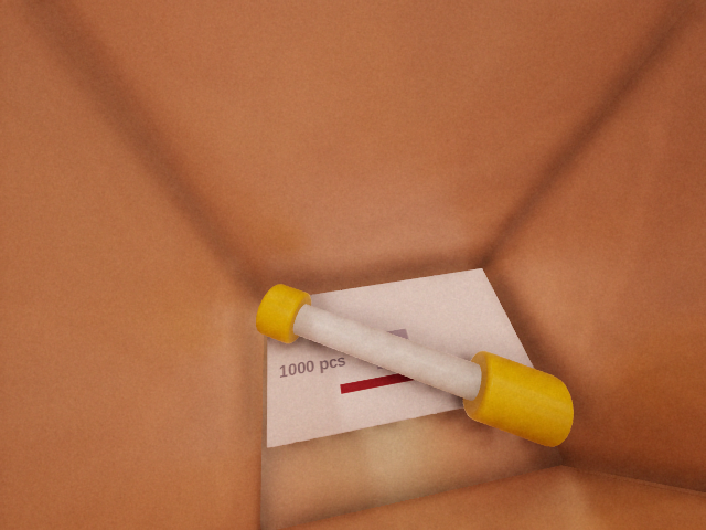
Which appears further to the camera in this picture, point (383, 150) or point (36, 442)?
point (383, 150)

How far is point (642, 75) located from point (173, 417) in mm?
90

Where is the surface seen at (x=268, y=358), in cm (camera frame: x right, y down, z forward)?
(-2.2, 2.4, 6.6)

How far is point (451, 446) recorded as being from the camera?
68mm

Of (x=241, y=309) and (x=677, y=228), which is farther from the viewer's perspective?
(x=241, y=309)

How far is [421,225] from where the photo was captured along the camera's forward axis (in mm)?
67

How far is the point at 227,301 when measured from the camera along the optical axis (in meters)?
0.060

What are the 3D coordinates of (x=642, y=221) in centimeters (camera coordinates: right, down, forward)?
(5.0, -0.7, 4.3)

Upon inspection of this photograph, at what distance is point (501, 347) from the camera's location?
6.8cm

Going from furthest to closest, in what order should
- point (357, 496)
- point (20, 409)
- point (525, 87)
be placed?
point (357, 496) > point (525, 87) > point (20, 409)

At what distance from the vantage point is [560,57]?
0.125 feet

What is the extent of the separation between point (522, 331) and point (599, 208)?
0.132 ft

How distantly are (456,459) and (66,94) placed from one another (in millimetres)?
99

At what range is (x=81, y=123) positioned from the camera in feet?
0.094

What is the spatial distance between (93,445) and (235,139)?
0.135 feet

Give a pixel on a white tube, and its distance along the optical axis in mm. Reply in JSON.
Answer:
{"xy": [520, 400], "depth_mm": 48}

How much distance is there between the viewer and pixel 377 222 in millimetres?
63

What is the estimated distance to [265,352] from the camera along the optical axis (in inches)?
3.20
